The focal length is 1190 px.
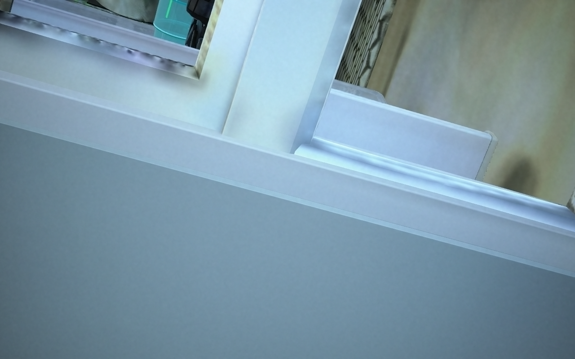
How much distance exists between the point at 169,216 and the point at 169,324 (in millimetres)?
136

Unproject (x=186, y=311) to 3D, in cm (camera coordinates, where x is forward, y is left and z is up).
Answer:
(136.4, 11.6, -15.1)

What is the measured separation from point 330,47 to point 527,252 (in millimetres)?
339

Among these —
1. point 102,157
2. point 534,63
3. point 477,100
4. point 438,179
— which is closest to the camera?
point 102,157

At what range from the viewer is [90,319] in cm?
135.9

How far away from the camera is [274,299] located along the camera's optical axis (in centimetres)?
136.7

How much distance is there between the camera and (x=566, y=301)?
139.8 centimetres

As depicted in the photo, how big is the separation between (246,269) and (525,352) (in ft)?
1.16

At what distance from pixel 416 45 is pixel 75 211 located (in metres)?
1.26

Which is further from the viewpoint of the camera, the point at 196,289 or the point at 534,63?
the point at 534,63

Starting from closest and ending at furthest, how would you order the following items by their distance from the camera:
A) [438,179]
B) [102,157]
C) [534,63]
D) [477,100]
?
[102,157] → [438,179] → [534,63] → [477,100]

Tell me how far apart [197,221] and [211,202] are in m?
0.03

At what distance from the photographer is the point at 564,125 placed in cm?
159.8

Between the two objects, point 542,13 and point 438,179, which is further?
point 542,13

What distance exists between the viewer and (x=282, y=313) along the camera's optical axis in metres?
1.38

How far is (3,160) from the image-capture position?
1.28 m

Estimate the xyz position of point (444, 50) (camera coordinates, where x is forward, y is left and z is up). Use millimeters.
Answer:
(2225, -294, 241)

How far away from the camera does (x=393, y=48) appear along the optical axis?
2606 millimetres

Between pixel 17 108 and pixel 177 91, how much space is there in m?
0.17

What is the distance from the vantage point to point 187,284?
1351 millimetres

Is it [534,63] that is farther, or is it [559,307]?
[534,63]

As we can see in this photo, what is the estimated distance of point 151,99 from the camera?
4.266ft

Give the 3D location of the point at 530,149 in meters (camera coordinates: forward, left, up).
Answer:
(1.694, -0.345, 0.043)
